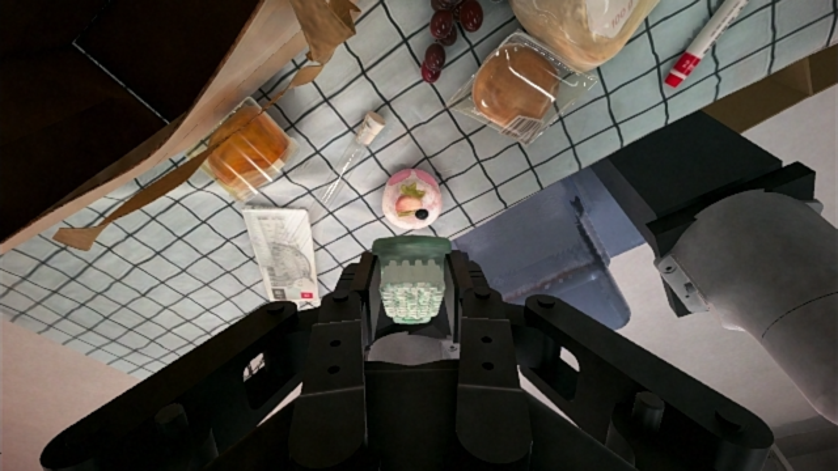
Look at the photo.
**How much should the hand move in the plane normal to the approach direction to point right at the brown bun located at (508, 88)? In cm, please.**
The in-plane displacement from the gripper axis to the brown bun located at (508, 88) amounts to 8.4 cm to the right and 8.2 cm up.

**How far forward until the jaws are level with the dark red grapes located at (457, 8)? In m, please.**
Approx. 0.208 m.

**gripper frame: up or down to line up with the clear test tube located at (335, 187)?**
For pointing at the clear test tube located at (335, 187), the required vertical shift in the gripper's own frame is down.

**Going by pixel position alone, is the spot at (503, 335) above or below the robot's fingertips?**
The spot at (503, 335) appears below the robot's fingertips in the picture.

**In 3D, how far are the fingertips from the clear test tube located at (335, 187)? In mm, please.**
About 281 mm from the clear test tube located at (335, 187).

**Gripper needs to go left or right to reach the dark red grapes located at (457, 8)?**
right

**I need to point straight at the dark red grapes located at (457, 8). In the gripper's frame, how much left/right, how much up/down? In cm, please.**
In the tool frame, pointing the fingers straight at the dark red grapes located at (457, 8) calls for a shift of 3.9 cm to the right and 14.3 cm up.

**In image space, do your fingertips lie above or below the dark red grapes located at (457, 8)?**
In the 2D image, the fingertips are below the dark red grapes located at (457, 8).

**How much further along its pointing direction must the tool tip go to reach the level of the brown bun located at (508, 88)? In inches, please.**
Roughly 8.0 in.

